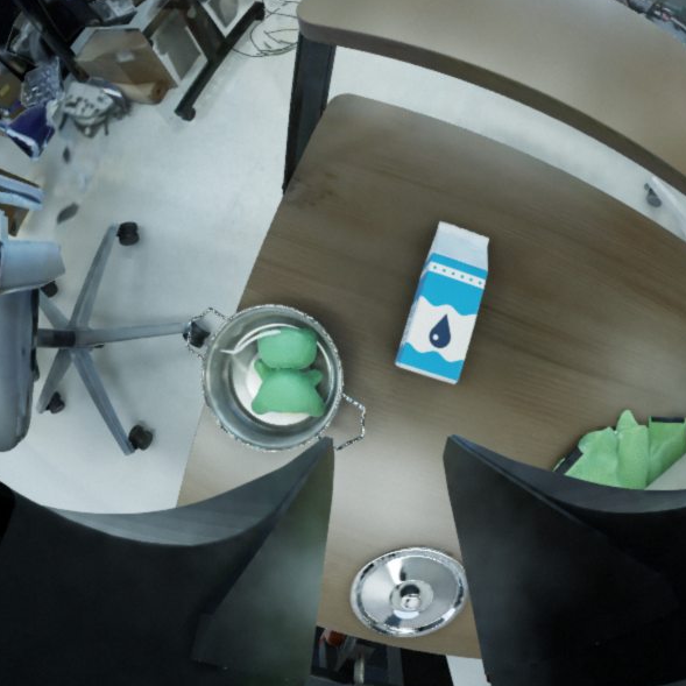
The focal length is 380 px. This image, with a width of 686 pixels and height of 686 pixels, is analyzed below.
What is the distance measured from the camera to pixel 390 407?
27.5 centimetres

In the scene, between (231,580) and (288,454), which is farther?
(288,454)

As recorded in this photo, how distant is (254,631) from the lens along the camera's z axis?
3.5cm

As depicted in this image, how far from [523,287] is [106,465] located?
4.197 ft

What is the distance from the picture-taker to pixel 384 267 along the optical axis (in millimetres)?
278

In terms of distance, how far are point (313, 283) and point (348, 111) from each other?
154 mm

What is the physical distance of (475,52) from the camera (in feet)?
0.489

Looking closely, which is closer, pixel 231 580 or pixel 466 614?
pixel 231 580

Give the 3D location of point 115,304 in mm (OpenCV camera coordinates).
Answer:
(-709, -110, 1047)

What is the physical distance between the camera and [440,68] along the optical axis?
16.1 centimetres

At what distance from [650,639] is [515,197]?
0.310m

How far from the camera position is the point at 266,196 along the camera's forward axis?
1011 mm

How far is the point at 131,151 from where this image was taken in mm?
1054

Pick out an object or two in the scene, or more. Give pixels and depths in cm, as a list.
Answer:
- green plush toy (296, 351): 24.9 cm
- silver lid (407, 608): 25.6 cm

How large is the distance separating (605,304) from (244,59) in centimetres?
133.0

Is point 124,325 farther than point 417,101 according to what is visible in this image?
Yes

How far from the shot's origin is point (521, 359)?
0.268 metres

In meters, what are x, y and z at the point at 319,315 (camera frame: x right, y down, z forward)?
(-0.017, -0.020, 0.280)
